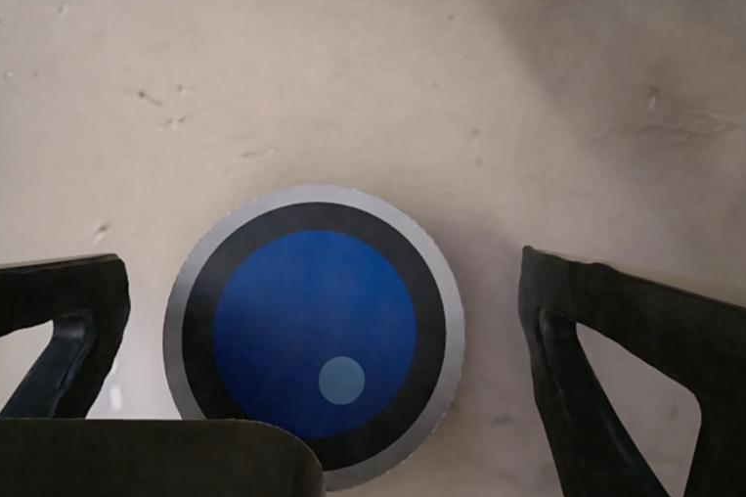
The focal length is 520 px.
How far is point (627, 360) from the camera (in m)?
0.136
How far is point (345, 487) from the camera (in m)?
0.088
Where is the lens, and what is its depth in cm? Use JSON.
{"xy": [283, 300], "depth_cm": 9.4}
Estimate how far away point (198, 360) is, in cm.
9.2
